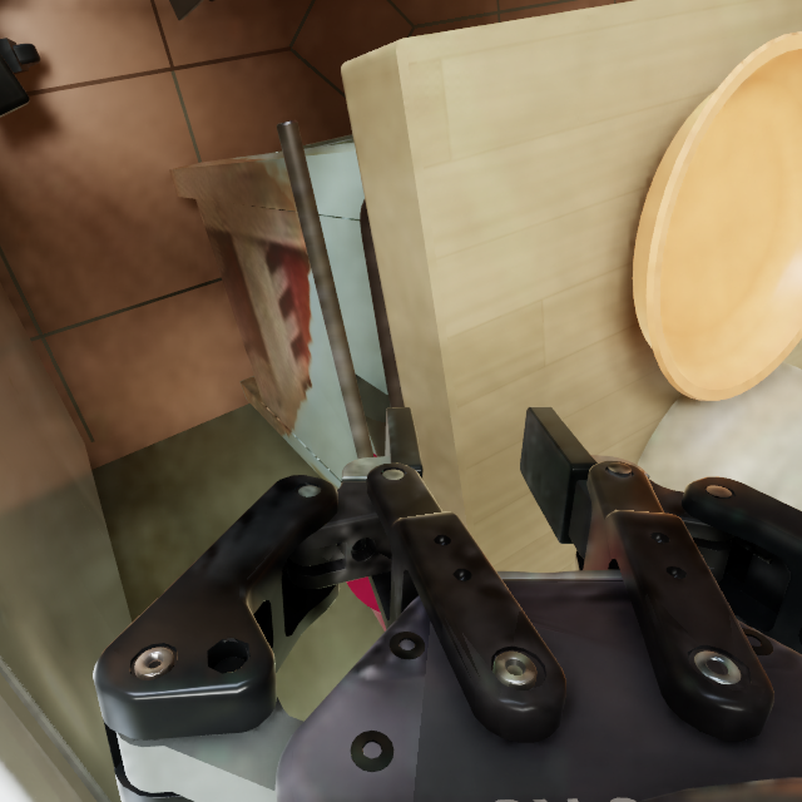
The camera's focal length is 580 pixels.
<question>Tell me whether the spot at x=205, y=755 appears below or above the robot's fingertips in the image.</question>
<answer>below</answer>
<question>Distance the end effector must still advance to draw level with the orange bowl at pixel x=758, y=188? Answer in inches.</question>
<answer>7.6in</answer>
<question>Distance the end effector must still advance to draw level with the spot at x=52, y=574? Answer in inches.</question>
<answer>6.3in</answer>
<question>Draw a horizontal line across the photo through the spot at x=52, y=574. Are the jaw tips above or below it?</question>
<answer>above</answer>
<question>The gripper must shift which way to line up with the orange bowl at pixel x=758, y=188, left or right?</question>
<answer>right</answer>
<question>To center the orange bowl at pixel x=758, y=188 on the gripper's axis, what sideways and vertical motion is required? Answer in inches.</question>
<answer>7.8in right / 2.4in up</answer>
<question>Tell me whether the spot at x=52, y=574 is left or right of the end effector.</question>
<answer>left</answer>
